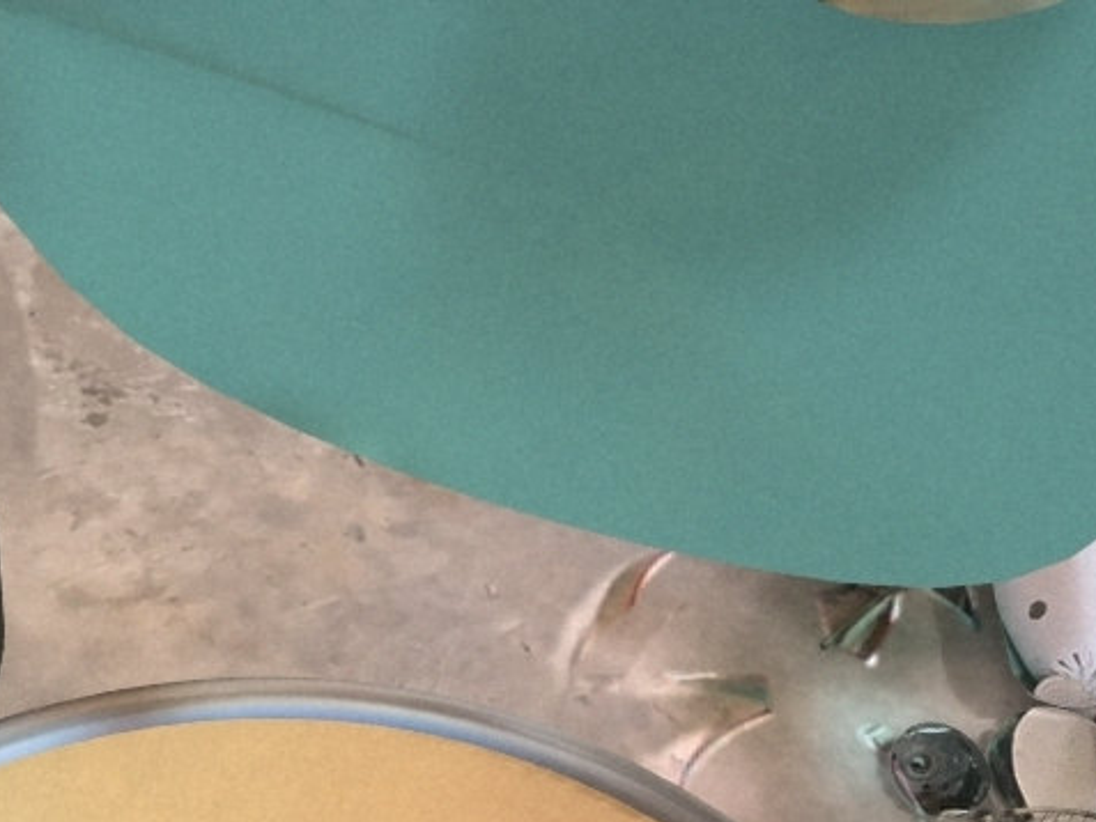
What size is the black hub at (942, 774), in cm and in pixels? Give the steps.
Actual size: about 7.4 cm
Opposite edges: (902, 734), (975, 807)
Size in the image = sqrt((975 - 902)^2 + (807 - 734)^2) = 103 px
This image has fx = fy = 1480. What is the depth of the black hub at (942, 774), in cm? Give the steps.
Depth = focal length * actual size / size in the image = 1480 * 7.4 / 103 = 106.3 cm
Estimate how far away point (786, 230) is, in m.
0.234
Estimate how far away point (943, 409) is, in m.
0.251
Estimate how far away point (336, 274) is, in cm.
25.1
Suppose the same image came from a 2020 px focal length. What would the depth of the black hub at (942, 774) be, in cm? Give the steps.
Depth = focal length * actual size / size in the image = 2020 * 7.4 / 103 = 145.1 cm
